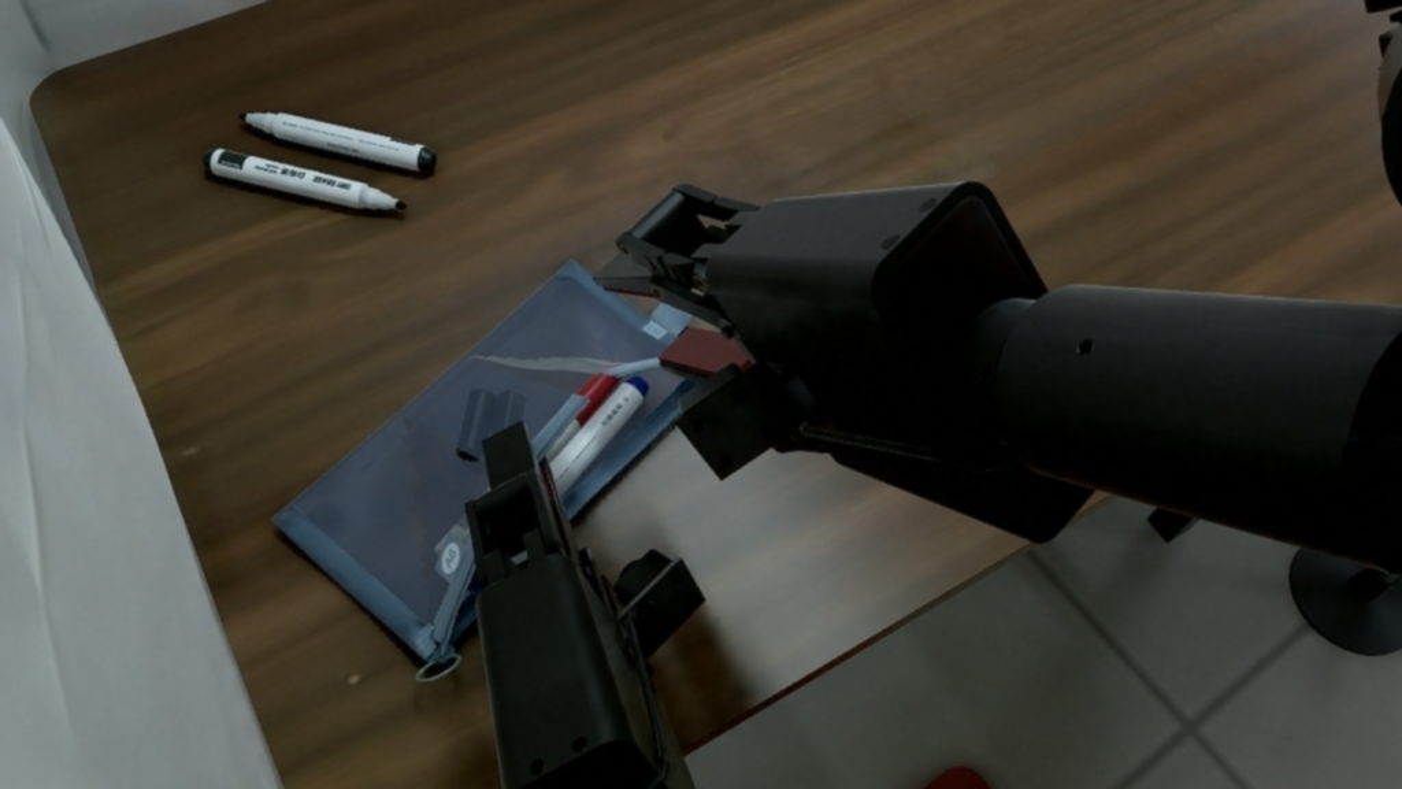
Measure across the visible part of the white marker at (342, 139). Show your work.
Physical size ≈ 13.9 cm
Edges: (238, 115), (436, 161)
Size in pixels = √((436 − 238)² + (161 − 115)²) = 203 px
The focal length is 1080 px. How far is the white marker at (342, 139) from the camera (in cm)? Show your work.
Depth = focal length × physical size ÷ size in pixels = 1080 × 13.9 ÷ 203 = 74.0 cm
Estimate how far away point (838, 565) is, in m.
0.57
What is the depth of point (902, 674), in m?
1.30
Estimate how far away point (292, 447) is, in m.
0.60
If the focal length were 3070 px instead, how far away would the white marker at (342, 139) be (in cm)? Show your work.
Depth = focal length × physical size ÷ size in pixels = 3070 × 13.9 ÷ 203 = 210.2 cm
